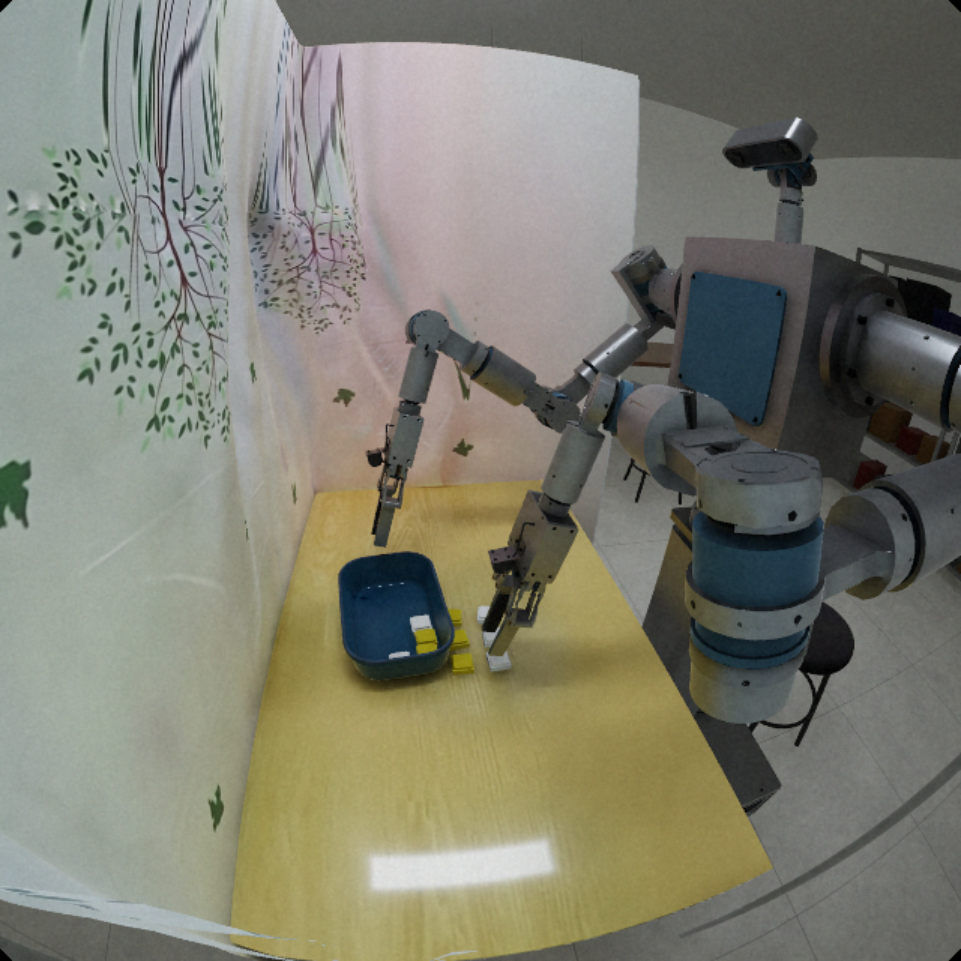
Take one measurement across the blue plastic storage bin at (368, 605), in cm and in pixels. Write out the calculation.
True span ~ 16.2 cm
Edge pixels: (341, 622), (447, 608)
Span in pixels = sqrt((447 - 341)**2 + (622 - 608)**2) = 107 px
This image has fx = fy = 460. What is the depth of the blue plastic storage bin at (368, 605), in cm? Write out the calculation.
Distance = focal length * true span / span in pixels = 460 * 16.2 / 107 = 69.6 cm
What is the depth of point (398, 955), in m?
0.277
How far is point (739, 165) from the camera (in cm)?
46.5
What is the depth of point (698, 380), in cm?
59.8
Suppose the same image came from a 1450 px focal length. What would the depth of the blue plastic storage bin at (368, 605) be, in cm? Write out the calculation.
Distance = focal length * true span / span in pixels = 1450 * 16.2 / 107 = 219.5 cm
